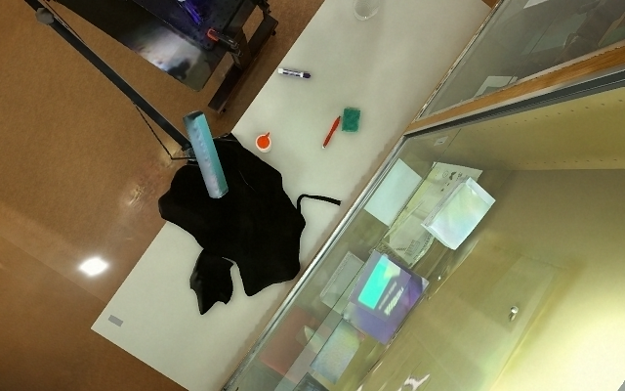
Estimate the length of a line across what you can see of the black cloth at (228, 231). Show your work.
True size: about 56.0 cm
Endpoints: (166, 192), (296, 273)
Size in pixels = sqrt((296 - 166)^2 + (273 - 192)^2) = 153 px
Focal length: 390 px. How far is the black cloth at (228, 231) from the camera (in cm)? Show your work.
Depth = focal length * true size / size in pixels = 390 * 56.0 / 153 = 142.7 cm
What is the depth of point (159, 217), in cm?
218.5
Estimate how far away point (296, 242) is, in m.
1.469
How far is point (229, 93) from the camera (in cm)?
206.6
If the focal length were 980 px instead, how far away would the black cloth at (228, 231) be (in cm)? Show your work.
Depth = focal length * true size / size in pixels = 980 * 56.0 / 153 = 358.7 cm
